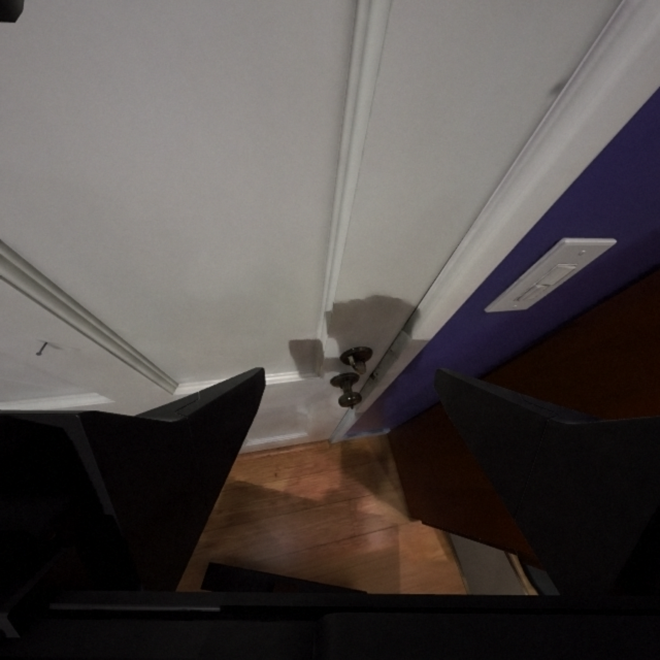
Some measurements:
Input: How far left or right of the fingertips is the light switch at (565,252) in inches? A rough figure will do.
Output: right: 10
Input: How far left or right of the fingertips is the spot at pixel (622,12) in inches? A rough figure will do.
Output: right: 6
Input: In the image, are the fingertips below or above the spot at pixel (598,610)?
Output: above
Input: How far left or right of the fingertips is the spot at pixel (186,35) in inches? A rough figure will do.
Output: left: 3
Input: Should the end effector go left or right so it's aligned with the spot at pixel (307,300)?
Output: left
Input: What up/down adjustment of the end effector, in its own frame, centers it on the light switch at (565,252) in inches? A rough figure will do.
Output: up: 3
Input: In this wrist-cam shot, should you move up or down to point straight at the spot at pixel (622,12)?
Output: up
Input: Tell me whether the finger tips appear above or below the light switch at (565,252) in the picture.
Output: below
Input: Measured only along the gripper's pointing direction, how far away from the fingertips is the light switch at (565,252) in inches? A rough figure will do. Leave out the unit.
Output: 7
